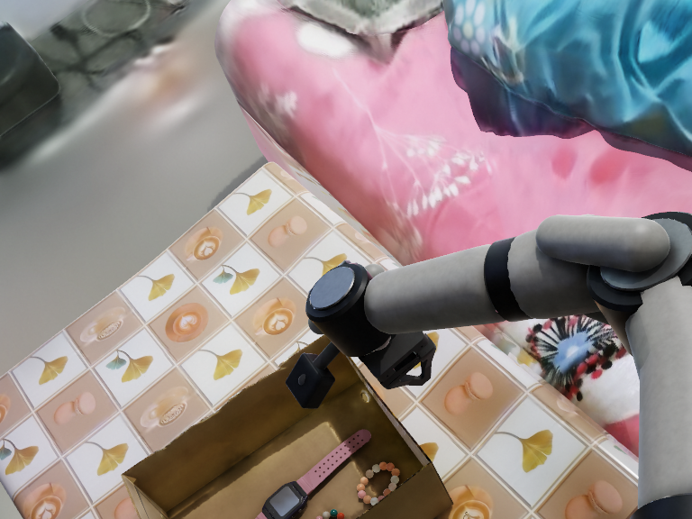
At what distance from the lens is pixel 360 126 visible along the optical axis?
4.962 ft

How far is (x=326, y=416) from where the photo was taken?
4.177 ft

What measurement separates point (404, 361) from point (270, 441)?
351 mm

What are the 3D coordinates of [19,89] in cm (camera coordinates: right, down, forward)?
(-86.7, -45.1, 261.5)

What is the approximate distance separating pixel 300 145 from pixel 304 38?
21.2cm

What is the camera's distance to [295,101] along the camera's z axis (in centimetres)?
160.9

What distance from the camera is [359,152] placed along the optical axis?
1.492m

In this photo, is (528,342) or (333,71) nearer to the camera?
(528,342)

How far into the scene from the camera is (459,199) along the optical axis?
1.371 metres

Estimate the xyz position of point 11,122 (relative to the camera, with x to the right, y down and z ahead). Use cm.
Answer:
(-90.3, -37.0, 265.5)

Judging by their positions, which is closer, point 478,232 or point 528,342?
point 528,342

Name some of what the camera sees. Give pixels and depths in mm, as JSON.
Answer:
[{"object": "orange pink bead bracelet", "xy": [360, 487], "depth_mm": 1187}, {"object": "pink strap watch", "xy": [298, 497], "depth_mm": 1199}]

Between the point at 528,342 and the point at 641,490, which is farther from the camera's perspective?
the point at 528,342

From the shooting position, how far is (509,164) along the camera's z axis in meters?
1.376

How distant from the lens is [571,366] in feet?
3.869

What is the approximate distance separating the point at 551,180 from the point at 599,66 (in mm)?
170

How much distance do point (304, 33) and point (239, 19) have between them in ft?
0.506

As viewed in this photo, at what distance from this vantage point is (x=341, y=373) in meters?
1.265
